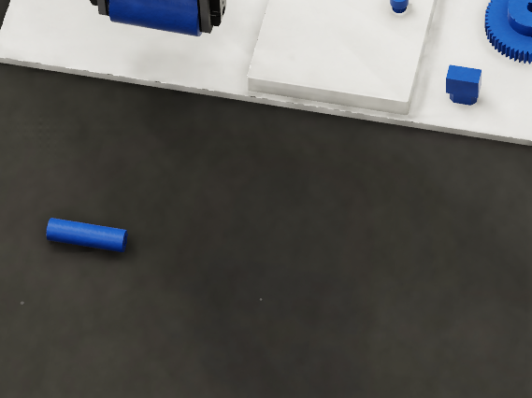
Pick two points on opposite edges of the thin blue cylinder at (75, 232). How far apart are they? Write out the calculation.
Physical size ≈ 5.0 cm
Edges: (46, 228), (126, 241)
Apparent size = √((126 − 46)² + (241 − 228)²) = 81 px
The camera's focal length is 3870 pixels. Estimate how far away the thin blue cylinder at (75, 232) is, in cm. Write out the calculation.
Distance = focal length × physical size ÷ apparent size = 3870 × 5.0 ÷ 81 = 238.9 cm
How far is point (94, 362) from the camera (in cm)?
234.0
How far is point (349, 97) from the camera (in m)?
2.438
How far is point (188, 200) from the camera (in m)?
2.414
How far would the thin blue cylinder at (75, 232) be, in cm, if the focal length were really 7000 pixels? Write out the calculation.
Distance = focal length × physical size ÷ apparent size = 7000 × 5.0 ÷ 81 = 432.1 cm
